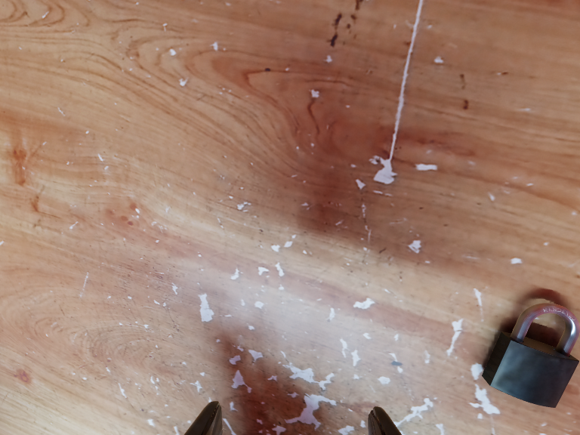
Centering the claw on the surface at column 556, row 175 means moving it 13 cm to the right and 8 cm up.
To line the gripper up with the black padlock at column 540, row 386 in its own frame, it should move 12 cm to the right and 2 cm down.
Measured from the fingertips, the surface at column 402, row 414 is 11 cm away.
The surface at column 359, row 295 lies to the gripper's right.
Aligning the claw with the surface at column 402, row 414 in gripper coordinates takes 7 cm to the right and 6 cm down.
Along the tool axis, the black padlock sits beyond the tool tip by 4 cm.
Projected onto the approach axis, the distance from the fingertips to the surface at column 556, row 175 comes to 6 cm.
